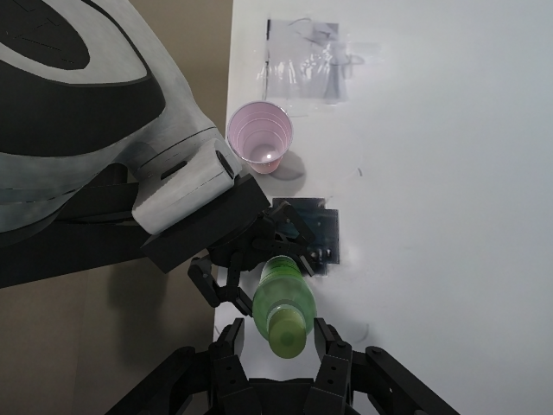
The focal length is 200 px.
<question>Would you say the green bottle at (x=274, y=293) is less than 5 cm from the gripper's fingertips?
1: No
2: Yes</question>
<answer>2</answer>
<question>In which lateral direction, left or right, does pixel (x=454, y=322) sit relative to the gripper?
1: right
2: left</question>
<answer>1</answer>
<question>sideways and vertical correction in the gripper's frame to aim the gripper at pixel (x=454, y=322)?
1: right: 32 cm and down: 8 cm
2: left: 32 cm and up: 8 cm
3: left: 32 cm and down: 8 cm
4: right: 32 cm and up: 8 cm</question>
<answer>1</answer>
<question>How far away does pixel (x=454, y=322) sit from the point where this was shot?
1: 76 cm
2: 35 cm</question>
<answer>2</answer>
